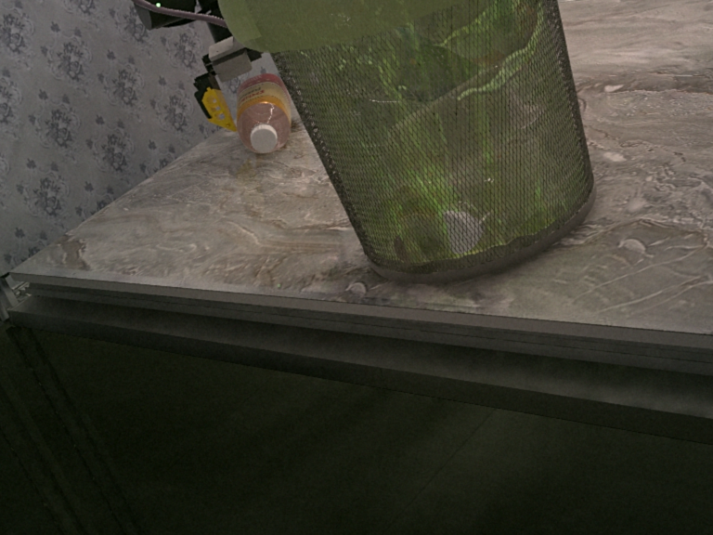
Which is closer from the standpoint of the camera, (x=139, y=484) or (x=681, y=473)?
(x=681, y=473)

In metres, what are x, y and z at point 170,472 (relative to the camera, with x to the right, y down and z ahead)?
(-0.374, 0.411, 2.352)

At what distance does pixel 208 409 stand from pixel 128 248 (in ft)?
4.184

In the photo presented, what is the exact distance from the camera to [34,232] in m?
1.465

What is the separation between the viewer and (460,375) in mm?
926

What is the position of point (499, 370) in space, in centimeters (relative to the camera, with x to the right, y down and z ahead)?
(11.3, 8.1, 91.2)

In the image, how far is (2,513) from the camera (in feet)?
8.021

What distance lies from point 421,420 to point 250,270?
1.135m

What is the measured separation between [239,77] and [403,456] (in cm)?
79.1

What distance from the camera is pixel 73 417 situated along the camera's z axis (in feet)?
4.921

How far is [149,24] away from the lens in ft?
4.634

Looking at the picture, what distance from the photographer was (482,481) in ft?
6.459

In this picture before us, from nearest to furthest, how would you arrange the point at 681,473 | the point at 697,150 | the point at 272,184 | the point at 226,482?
the point at 697,150 < the point at 272,184 < the point at 681,473 < the point at 226,482

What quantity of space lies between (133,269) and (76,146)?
33.8 centimetres

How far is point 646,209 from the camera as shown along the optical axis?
0.948 metres

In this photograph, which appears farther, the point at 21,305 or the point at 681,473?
the point at 681,473

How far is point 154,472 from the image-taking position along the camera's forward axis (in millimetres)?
2374
